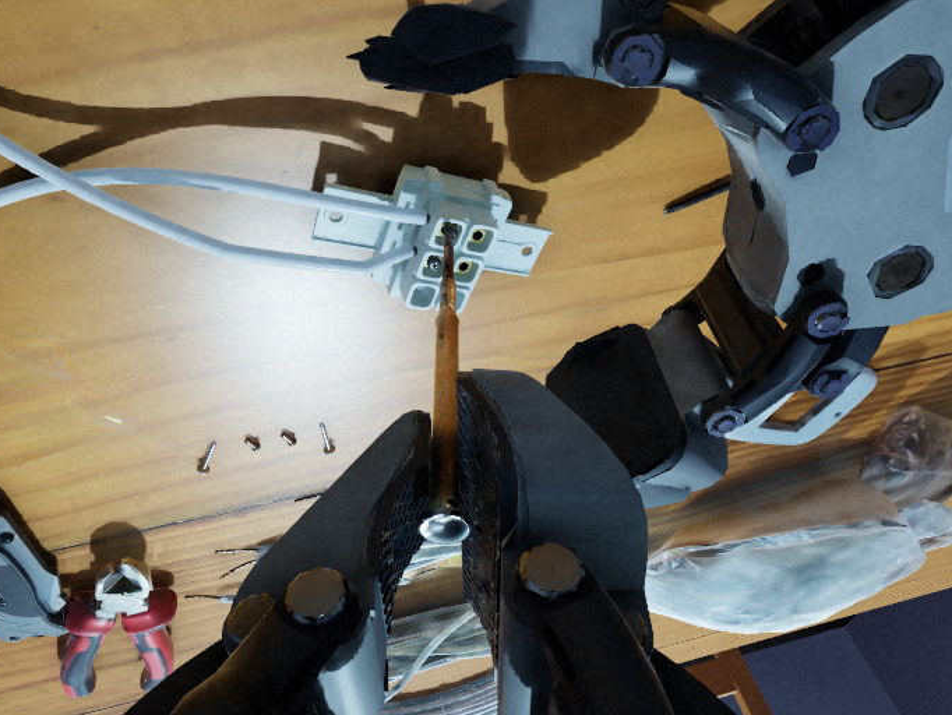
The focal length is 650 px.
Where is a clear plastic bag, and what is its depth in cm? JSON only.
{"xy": [836, 521], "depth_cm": 35.8}
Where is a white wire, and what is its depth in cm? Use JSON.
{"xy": [265, 189], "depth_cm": 17.5}
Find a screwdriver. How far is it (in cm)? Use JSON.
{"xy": [445, 495], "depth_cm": 11.2}
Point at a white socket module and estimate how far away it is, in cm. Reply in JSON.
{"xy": [485, 243], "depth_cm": 19.8}
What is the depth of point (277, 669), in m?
0.07
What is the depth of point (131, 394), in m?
0.24
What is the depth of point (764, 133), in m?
0.12
